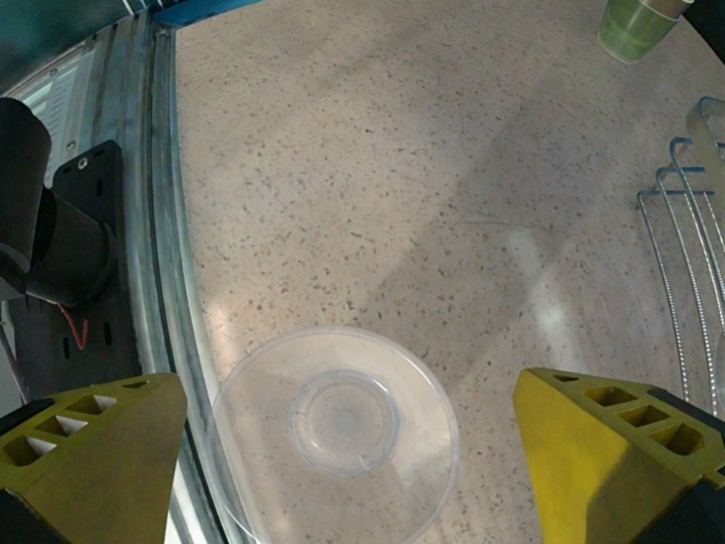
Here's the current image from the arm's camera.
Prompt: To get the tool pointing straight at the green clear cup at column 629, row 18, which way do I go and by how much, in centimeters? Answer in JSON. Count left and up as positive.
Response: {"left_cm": -25.8, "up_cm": 18.3}

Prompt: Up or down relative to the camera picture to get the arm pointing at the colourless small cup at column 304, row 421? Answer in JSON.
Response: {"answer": "down"}

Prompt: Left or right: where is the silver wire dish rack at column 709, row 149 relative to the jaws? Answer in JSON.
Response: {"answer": "right"}

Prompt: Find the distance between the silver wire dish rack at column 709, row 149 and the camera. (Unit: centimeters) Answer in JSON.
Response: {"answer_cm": 12.1}

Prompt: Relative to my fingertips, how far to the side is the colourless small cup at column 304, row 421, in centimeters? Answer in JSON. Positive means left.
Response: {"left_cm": 2.5}

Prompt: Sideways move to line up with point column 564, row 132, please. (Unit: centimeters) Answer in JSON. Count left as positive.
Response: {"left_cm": -16.7}

